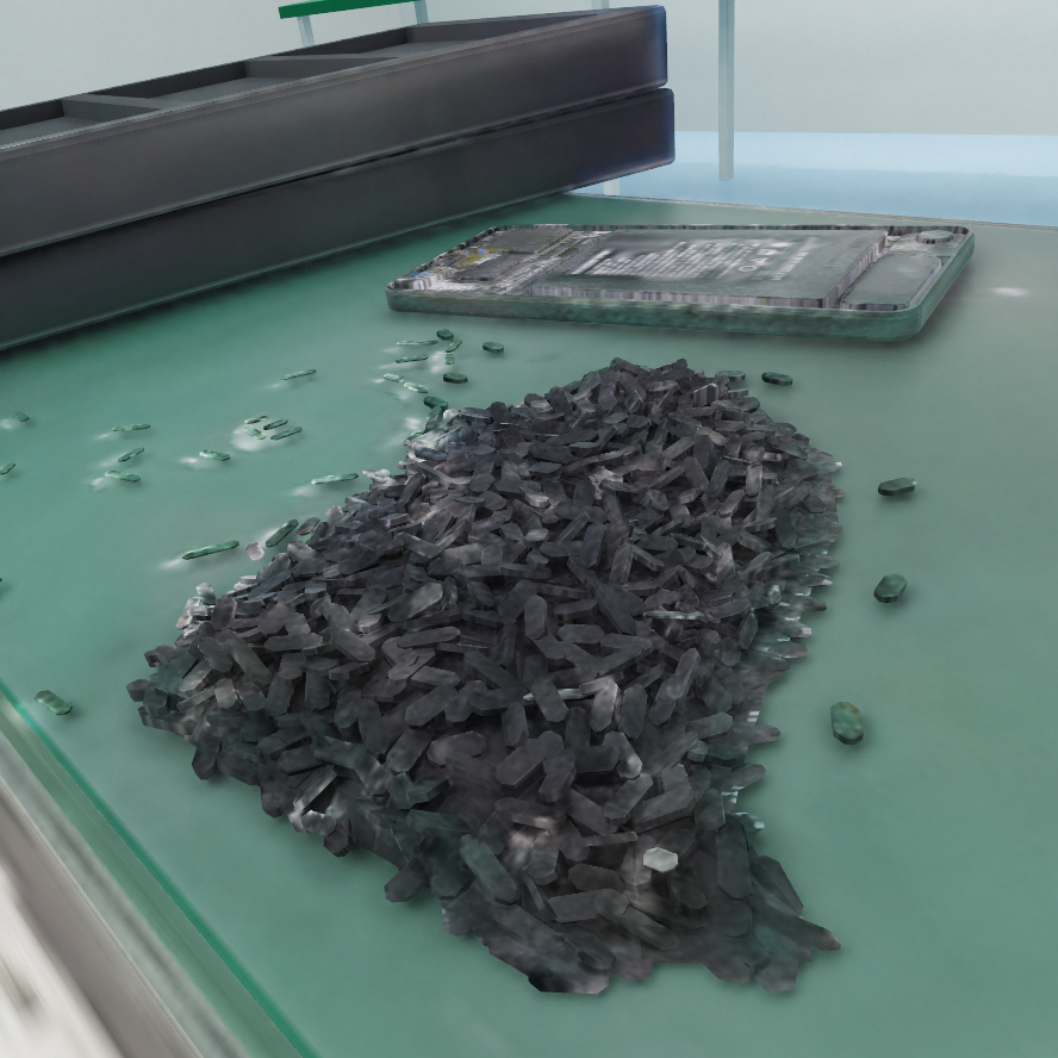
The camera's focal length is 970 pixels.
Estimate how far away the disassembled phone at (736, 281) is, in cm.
28.3
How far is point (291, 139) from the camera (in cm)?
36.0
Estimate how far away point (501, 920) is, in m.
0.114
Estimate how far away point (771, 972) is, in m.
0.105
